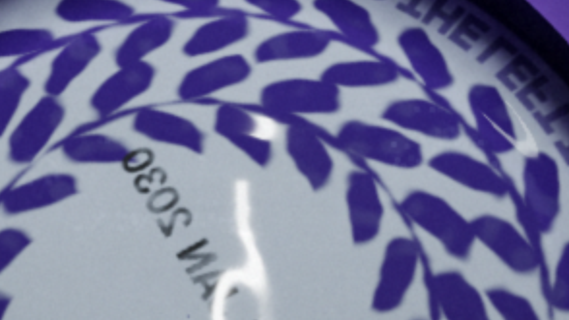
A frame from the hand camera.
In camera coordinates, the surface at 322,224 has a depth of 9cm.
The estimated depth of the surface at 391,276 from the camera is 9cm.
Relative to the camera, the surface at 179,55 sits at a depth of 10cm.
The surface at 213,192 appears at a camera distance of 9cm.
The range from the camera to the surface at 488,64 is 10cm.
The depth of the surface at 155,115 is 10cm.
